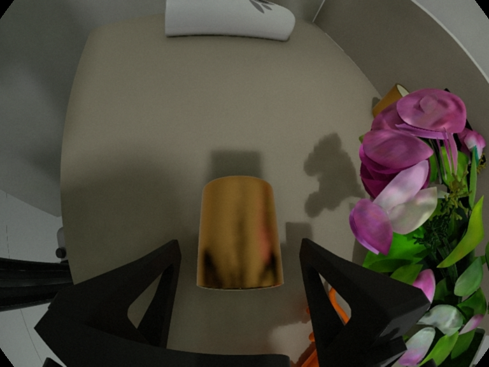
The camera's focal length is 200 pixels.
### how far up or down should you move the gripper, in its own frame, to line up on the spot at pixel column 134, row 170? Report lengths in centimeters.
up by 3.2 centimeters

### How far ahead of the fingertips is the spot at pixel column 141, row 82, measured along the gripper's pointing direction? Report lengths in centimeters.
about 12.0 centimeters

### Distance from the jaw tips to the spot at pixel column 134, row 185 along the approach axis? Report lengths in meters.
about 0.042 meters

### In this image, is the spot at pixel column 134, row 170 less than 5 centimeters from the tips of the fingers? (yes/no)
no

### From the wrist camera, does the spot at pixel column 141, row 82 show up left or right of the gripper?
left

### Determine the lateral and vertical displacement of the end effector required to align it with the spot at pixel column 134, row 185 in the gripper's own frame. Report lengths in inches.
left by 3.3 inches; up by 0.9 inches

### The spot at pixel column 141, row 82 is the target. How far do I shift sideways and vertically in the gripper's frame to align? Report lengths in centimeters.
left by 10.6 centimeters; up by 10.9 centimeters

